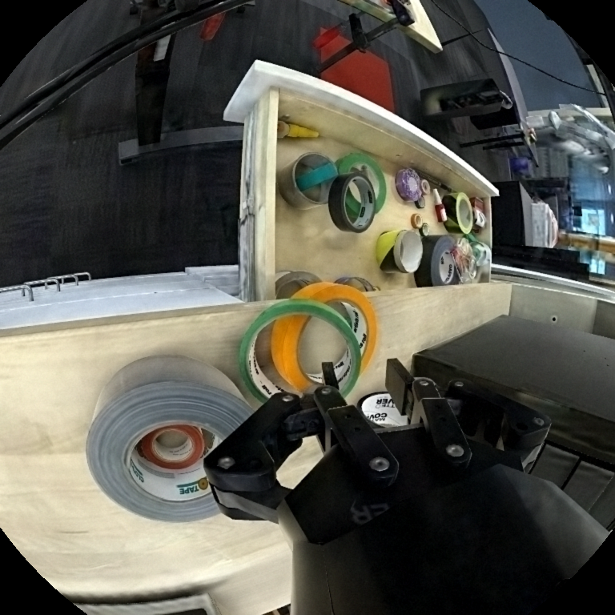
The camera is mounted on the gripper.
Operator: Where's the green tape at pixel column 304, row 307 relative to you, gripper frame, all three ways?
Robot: Left: 3.7 centimetres, up: 4.1 centimetres, forward: 2.0 centimetres.
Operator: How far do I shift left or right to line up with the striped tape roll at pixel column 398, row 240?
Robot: Right: 12.5 centimetres.
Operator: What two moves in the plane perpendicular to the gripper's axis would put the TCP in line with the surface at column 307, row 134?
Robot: Left: 3.6 centimetres, up: 28.0 centimetres.
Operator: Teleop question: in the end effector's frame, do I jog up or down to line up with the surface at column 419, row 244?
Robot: Up.
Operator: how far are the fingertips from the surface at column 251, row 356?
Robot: Around 8.4 centimetres.
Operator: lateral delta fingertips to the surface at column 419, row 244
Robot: Right: 18.4 centimetres.
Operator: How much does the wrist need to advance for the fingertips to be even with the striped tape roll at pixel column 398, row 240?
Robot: Around 29.5 centimetres.
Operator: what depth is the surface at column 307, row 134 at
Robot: Around 35.0 centimetres.
